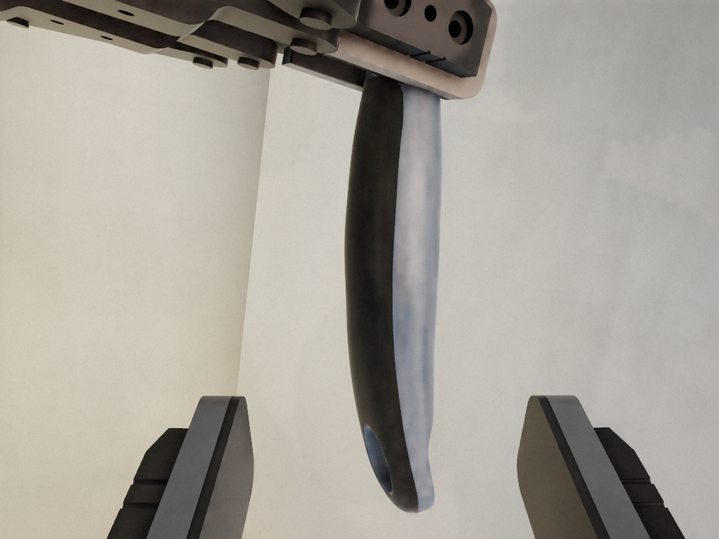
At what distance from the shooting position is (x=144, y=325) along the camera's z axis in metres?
0.39

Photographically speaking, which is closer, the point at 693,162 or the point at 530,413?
the point at 530,413

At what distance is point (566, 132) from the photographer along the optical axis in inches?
8.46

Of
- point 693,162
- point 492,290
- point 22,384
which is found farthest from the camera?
point 22,384

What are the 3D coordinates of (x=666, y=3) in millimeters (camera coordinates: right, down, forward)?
(103, -89, 187)

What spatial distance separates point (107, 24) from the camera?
10.8 centimetres

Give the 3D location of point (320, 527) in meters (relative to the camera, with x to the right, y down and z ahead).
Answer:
(-0.023, 0.151, 0.328)

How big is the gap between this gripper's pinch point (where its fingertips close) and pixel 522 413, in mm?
140

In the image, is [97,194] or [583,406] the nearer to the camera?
[583,406]

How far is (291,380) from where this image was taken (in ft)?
1.21

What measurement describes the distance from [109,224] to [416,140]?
302 mm

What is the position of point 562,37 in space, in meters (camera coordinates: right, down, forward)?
(0.080, -0.091, 0.219)

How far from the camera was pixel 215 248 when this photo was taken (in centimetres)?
41.3

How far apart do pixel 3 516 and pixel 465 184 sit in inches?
13.51

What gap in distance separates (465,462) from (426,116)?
0.557 feet

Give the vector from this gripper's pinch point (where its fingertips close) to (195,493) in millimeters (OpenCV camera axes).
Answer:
(-27, -1, -21)

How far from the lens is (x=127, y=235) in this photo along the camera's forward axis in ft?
1.23

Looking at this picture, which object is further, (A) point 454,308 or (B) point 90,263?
(B) point 90,263

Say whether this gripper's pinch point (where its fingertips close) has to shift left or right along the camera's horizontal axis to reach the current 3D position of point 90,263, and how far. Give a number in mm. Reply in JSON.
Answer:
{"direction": "left", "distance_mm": 180}

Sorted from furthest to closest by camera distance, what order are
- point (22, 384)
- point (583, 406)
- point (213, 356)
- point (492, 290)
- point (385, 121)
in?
point (213, 356) → point (22, 384) → point (492, 290) → point (583, 406) → point (385, 121)

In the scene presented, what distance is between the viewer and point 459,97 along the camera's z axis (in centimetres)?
12.6

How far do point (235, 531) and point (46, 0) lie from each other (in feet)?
0.33

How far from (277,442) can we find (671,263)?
0.908 ft

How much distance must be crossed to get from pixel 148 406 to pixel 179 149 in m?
0.18

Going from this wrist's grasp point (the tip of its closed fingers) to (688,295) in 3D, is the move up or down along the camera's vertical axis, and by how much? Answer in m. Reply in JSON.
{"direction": "up", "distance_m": 0.023}

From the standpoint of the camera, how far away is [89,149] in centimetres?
35.8

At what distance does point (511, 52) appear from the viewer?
0.785 feet
